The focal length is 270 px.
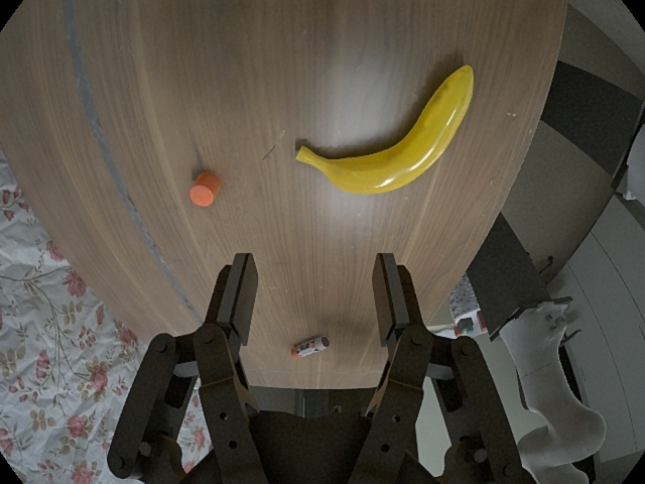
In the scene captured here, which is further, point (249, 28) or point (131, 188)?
point (131, 188)

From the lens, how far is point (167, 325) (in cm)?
50.9

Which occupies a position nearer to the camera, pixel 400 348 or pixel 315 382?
pixel 400 348

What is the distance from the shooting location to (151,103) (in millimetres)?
189

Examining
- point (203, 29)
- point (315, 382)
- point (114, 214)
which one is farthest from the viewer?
point (315, 382)

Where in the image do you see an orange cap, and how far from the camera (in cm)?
(211, 184), 24.1 cm

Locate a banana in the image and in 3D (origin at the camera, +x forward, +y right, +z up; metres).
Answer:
(354, 180), at (0.225, 0.028, 0.053)

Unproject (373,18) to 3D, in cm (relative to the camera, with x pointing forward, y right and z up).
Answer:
(15.0, 3.9, 17.1)

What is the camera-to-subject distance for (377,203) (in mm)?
280

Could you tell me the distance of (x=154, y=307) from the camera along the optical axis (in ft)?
1.485

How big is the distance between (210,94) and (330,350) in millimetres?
548

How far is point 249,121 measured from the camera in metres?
0.213

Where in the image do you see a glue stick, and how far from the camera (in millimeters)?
(324, 340), 503 millimeters

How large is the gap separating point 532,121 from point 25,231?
745 mm

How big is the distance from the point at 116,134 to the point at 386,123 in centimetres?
27.6

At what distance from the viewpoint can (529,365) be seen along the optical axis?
16.66 inches

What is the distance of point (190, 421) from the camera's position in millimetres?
746

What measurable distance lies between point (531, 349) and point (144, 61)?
31.52 inches

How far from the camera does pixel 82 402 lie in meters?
0.310

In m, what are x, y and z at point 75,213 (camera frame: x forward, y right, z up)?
(0.275, -0.374, 0.043)
